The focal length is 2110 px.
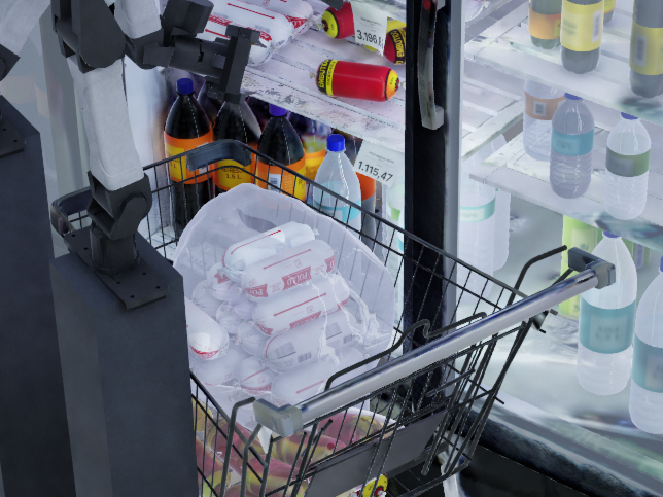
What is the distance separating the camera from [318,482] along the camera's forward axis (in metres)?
3.151

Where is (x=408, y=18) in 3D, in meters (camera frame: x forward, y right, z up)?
(3.218, 0.117, 0.351)

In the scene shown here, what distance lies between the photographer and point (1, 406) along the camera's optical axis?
3497mm

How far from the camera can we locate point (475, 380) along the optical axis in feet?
10.989

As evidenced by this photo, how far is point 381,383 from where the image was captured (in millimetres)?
2827

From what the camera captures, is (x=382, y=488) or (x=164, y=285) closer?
(x=164, y=285)

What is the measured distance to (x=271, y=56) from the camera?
367.7 cm

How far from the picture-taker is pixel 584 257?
3.043m

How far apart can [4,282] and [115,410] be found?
46.6 cm

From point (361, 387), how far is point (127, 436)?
0.414 m

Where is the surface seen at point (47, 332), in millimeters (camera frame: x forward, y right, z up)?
(3474, -467, -139)

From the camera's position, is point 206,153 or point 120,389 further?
point 206,153

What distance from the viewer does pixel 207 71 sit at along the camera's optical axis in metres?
3.442

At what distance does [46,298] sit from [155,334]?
51.4 centimetres

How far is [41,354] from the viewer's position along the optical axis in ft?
11.448

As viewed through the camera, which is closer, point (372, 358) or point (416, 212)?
point (372, 358)

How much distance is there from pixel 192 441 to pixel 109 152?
51.0 cm
